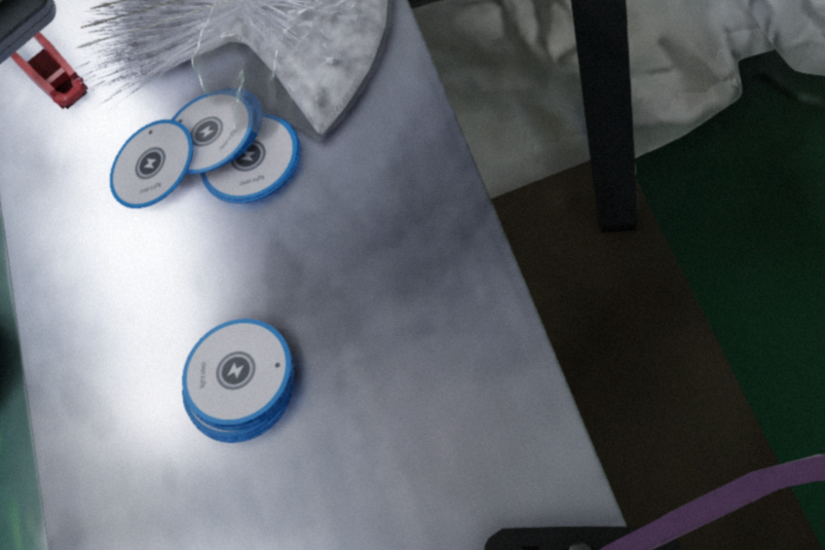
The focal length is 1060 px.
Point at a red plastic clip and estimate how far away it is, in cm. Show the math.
Position in the image: (57, 73)
Edges: (37, 85), (65, 59)
Apparent size = √((65 - 37)² + (85 - 59)²) = 38 px
Physical size ≈ 2.0 cm
Distance = focal length · physical size / apparent size = 1060 · 2.0 / 38 = 55.8 cm
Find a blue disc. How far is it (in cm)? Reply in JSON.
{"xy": [252, 432], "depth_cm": 45.1}
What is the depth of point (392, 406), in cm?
44.4
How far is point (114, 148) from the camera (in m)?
0.539
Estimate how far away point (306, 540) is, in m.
0.428
